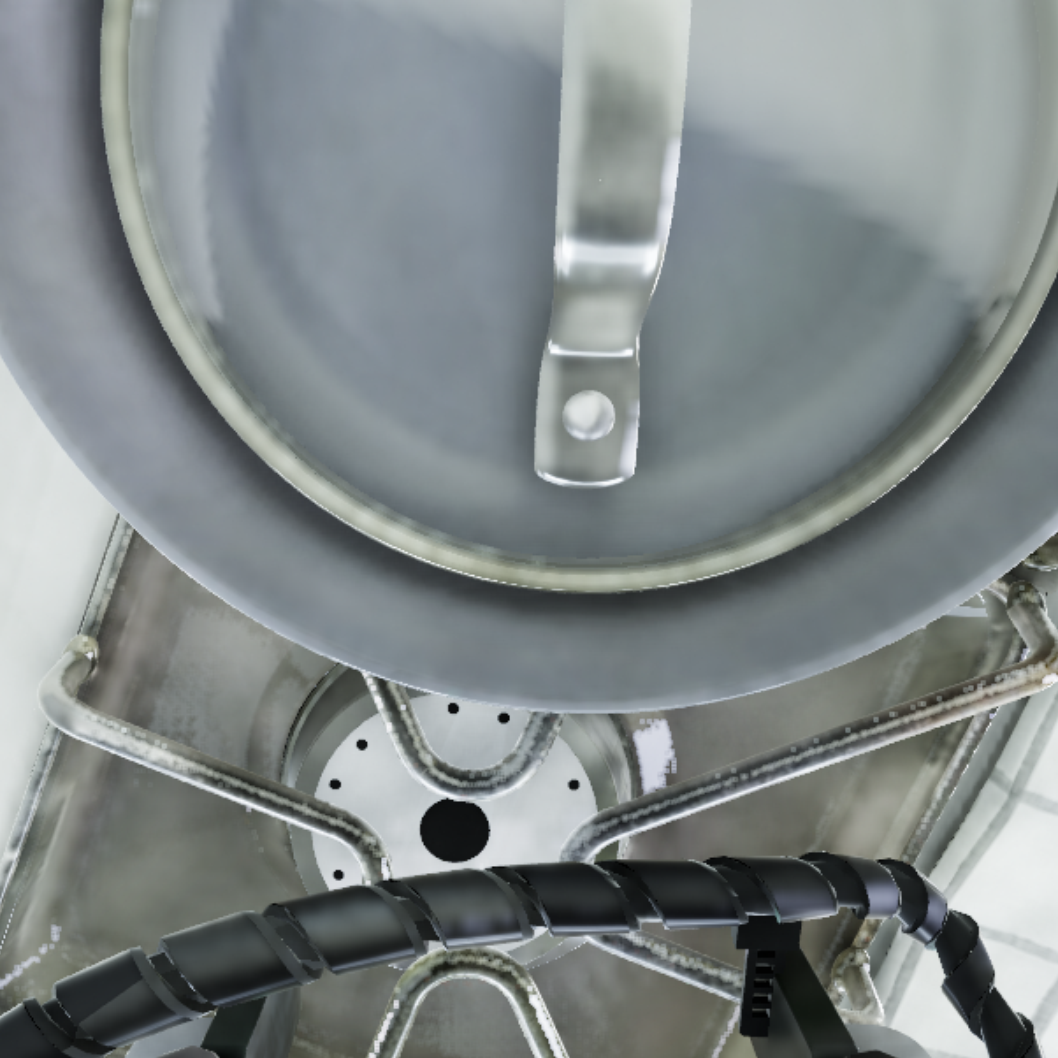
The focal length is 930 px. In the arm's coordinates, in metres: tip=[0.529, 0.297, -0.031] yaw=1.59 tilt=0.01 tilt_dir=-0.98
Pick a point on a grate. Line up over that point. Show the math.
Grate: pixel (1016, 600)
Going straight down, the gripper lands at: (520, 820)
Gap right in the image ≈ 0.118 m
Gap up in the image ≈ 0.059 m
Image right, in the arm's axes = (cos(yaw), sin(yaw)) = (cos(1.59), sin(1.59)) = (-0.019, 1.000)
Image up, in the arm's axes = (-sin(yaw), cos(yaw)) = (-1.000, -0.019)
Move = gap right · image right + gap up · image up = 0.118 · (-0.019, 1.000) + 0.059 · (-1.000, -0.019) = (-0.061, 0.117) m
New position = tip + move = (0.529, 0.297) + (-0.061, 0.117) = (0.468, 0.414) m
Distance to move = √((-0.061)² + 0.117²) = 0.132 m
Already lined up (within 0.02 m)? 0.132 ≥ 0.02, so no
